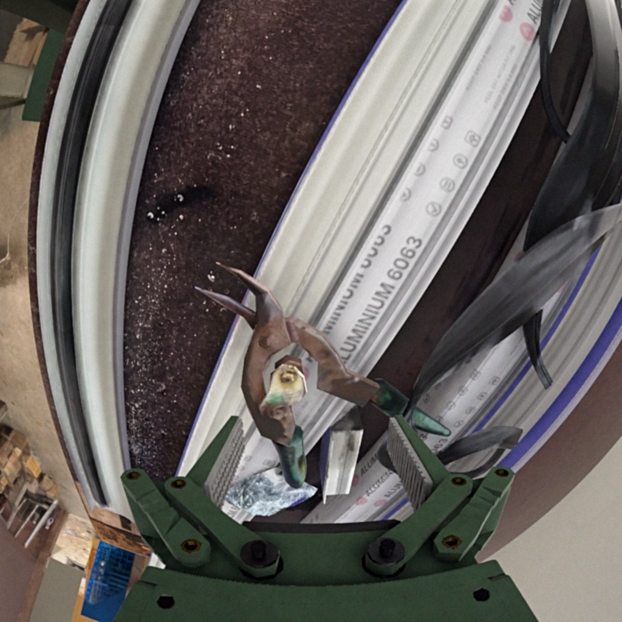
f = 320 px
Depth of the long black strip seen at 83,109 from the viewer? I'd estimate 6.2 in.
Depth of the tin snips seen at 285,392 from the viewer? I'd estimate 7.8 in.
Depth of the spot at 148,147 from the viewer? I'd estimate 7.9 in.
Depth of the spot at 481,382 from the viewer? I'd estimate 10.2 in.
